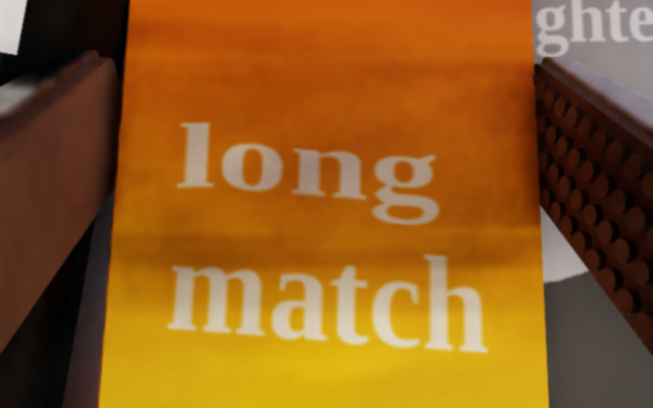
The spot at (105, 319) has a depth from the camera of three inches.
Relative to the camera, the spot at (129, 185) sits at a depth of three inches.
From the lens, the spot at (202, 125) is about three inches away.
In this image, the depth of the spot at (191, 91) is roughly three inches.
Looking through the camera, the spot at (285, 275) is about three inches away.
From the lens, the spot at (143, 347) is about three inches away.
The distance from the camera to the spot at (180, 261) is three inches.
